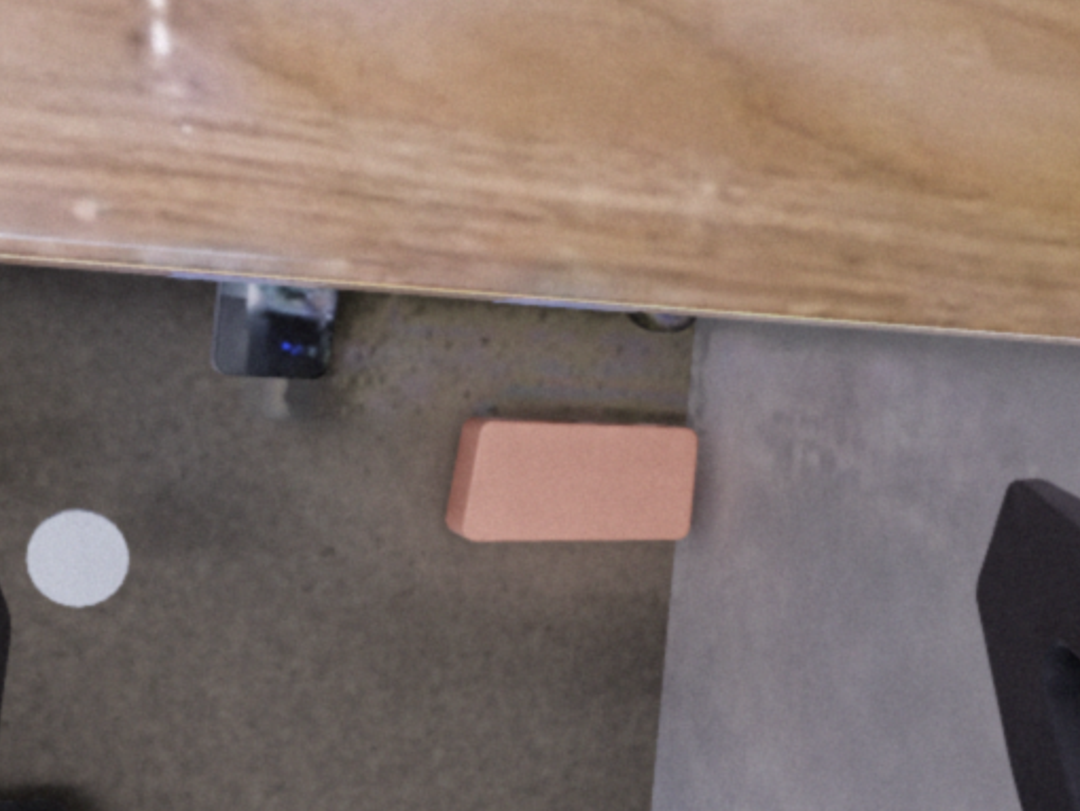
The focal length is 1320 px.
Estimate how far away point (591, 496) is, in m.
1.142
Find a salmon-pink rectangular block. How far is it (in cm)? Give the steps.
Position in the image: (606, 483)
Edge pixels: (453, 479), (694, 479)
Span in the image = 694 - 453 = 241 px
Actual span ≈ 21.4 cm
Distance from the camera = focal length * actual span / span in the image = 1320 * 21.4 / 241 = 117.2 cm
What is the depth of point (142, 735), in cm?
111.5
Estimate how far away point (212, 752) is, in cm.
113.7
